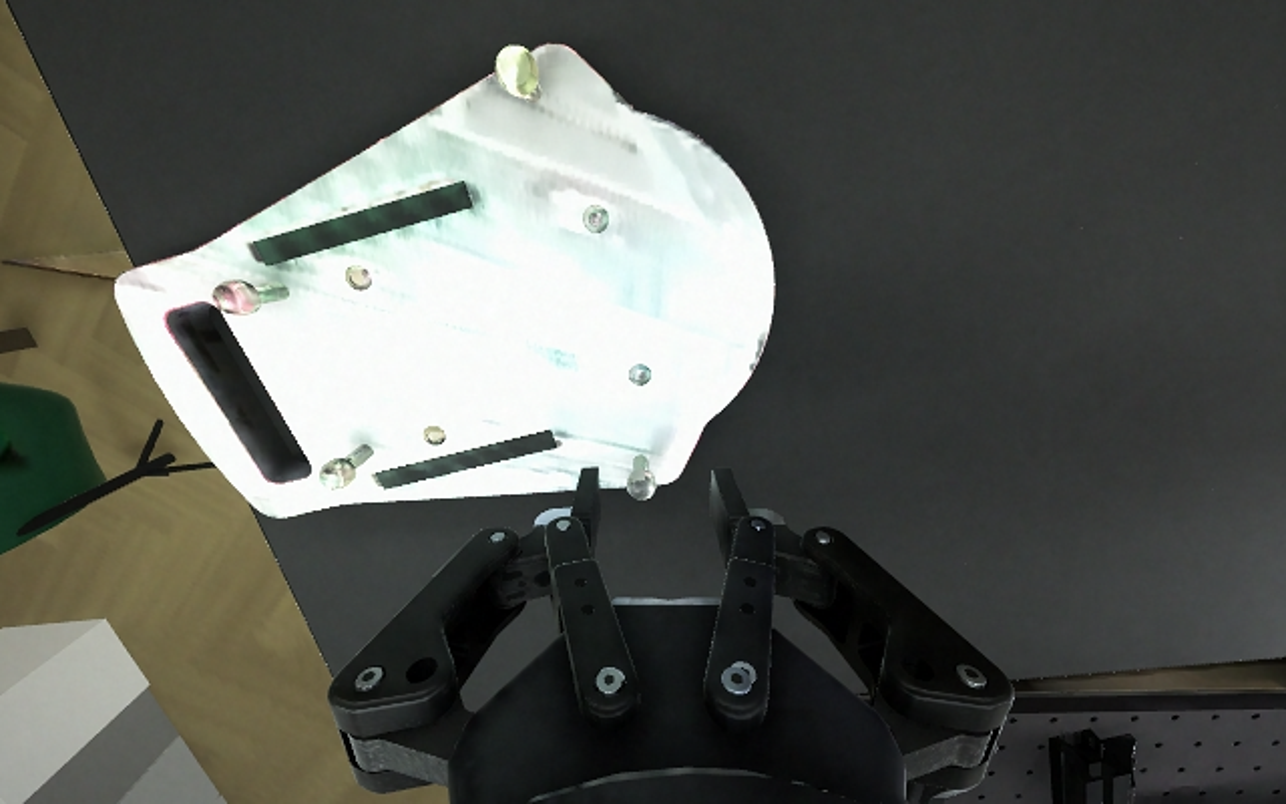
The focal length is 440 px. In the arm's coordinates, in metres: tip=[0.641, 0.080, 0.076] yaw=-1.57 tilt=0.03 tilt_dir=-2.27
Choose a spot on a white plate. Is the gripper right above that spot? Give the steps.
White plate: at (517, 310)
Where the gripper would land: (652, 451)
Error right in the picture ≈ -0.059 m
Error up in the picture ≈ 0.069 m
Picture right, in the arm's axes = (cos(yaw), sin(yaw)) = (cos(-1.57), sin(-1.57)) = (0.001, -1.000)
Picture up, in the arm's axes = (-sin(yaw), cos(yaw)) = (1.000, 0.001)
Move = error right × picture right + error up × picture up = -0.059 × (0.001, -1.000) + 0.069 × (1.000, 0.001) = (0.069, 0.059) m
New position = tip + move = (0.641, 0.080) + (0.069, 0.059) = (0.710, 0.139) m
Length of the move = √(0.069² + 0.059²) = 0.091 m
Lined up (within 0.02 m)? 0.091 ≥ 0.02, so no
